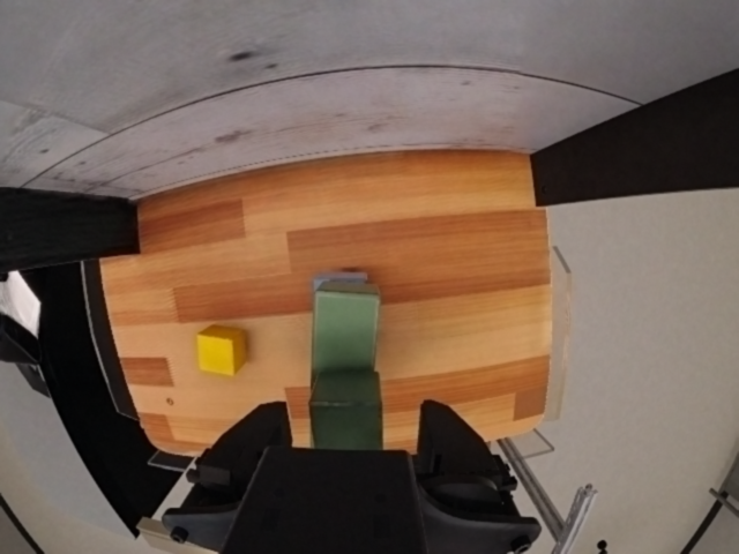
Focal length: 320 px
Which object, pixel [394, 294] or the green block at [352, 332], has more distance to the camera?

My answer is pixel [394, 294].

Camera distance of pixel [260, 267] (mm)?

About 224 millimeters.

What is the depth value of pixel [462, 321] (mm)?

Depth: 231 millimeters.

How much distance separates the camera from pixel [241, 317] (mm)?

229 millimeters or so.

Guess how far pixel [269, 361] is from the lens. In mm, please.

Roughly 234 millimeters from the viewpoint.

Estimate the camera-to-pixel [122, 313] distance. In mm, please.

About 229 millimeters.

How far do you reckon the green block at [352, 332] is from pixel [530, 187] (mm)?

Around 179 millimeters.

